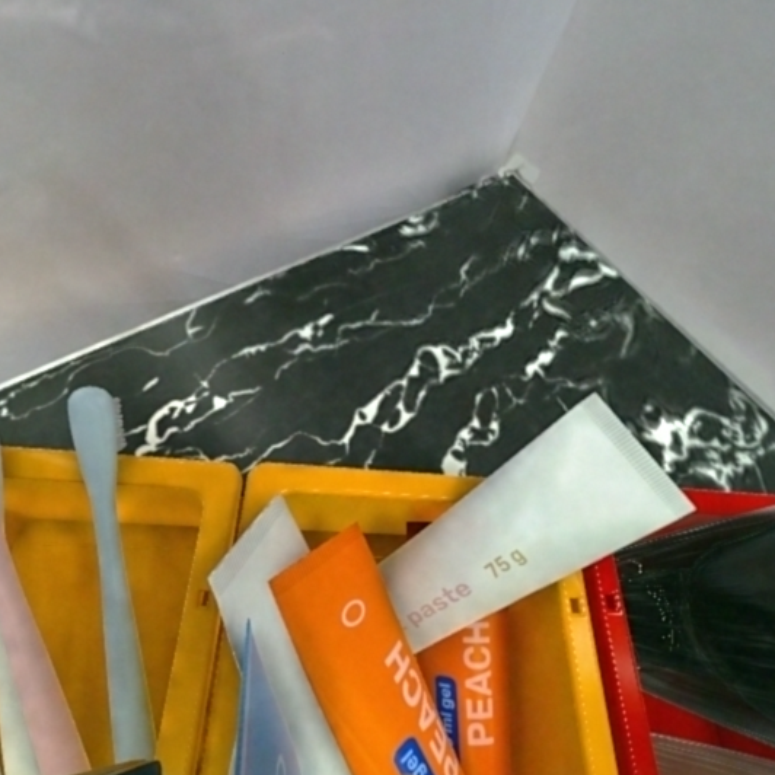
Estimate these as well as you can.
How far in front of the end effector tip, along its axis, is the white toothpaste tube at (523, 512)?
0.055 m.
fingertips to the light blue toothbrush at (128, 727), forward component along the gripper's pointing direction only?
0.055 m.
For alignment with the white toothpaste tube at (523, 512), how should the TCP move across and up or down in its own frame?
0.063 m to the right; 0.023 m up.
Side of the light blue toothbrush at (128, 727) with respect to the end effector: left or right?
Left.
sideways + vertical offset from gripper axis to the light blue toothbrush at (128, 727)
0.064 m to the left; 0.051 m down.
